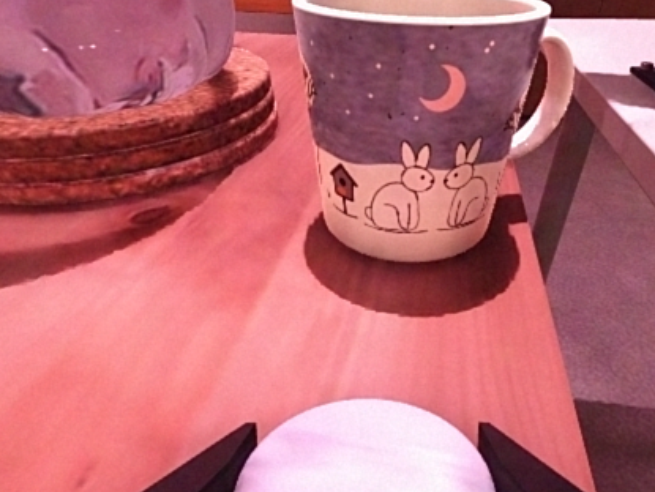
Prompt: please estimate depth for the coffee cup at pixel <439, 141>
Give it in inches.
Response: 4.9 inches

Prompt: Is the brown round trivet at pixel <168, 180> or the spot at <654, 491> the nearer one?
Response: the brown round trivet at pixel <168, 180>

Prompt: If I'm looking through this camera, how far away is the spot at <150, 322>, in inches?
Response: 5.6 inches

